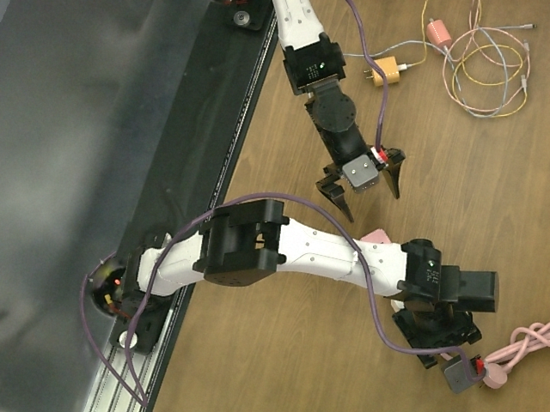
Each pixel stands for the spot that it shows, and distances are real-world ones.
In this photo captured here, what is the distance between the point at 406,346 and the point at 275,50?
583mm

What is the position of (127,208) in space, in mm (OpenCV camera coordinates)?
(-255, 4, 1588)

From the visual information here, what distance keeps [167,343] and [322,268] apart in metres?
0.460

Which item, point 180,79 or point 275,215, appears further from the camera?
point 180,79

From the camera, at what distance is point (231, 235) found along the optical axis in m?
1.171

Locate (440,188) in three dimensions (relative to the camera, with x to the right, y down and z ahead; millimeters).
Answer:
(277, -30, 1541)

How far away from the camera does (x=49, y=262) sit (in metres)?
1.569

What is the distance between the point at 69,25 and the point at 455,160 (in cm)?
75.9

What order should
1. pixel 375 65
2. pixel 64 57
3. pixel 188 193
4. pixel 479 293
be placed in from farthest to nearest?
pixel 64 57, pixel 188 193, pixel 375 65, pixel 479 293

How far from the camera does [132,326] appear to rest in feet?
4.352

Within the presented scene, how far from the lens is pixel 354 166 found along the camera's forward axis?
1.309 metres

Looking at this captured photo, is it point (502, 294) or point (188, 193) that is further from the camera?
point (188, 193)

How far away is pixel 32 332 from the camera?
5.021 ft

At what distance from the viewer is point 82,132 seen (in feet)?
5.399

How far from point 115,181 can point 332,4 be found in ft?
1.667

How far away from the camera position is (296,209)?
1.556 meters

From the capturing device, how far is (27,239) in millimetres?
1587
